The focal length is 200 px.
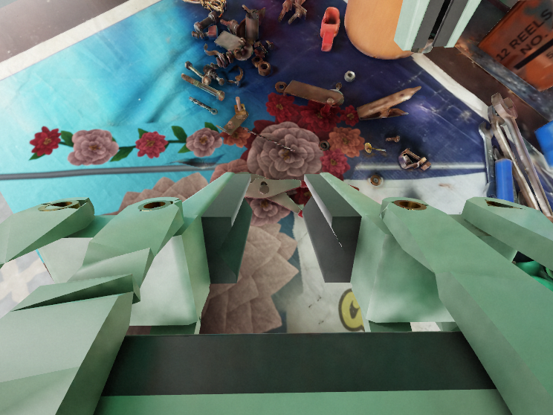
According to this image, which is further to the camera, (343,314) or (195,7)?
(195,7)

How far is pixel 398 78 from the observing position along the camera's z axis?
30.4 centimetres

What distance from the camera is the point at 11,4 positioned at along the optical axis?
308 millimetres

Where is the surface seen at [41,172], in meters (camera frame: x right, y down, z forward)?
(-0.287, -0.042, 0.248)

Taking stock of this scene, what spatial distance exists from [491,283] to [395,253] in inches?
0.79

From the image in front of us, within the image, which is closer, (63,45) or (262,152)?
(262,152)

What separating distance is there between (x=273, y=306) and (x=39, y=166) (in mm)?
329

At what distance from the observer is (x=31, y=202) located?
23.9 centimetres

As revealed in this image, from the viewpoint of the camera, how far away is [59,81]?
279mm

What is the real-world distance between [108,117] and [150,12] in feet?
0.62

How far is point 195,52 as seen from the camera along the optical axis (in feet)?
0.98

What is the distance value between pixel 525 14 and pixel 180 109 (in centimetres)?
48.3

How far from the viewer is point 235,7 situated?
12.78 inches

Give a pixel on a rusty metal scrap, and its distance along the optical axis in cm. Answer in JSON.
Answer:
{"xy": [379, 111], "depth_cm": 27.5}

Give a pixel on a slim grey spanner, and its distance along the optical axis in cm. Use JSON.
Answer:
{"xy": [489, 190], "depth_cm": 26.1}

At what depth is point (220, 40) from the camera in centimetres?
29.4

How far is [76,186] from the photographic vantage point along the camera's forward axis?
9.68 inches

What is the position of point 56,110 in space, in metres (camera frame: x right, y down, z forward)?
(-0.291, -0.128, 0.269)

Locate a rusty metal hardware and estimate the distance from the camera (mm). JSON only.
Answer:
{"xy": [405, 161], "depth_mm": 266}

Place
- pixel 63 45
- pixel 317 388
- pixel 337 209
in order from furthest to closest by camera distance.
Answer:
pixel 63 45 → pixel 337 209 → pixel 317 388

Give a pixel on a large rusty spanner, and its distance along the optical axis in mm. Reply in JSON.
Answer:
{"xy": [504, 109], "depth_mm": 262}
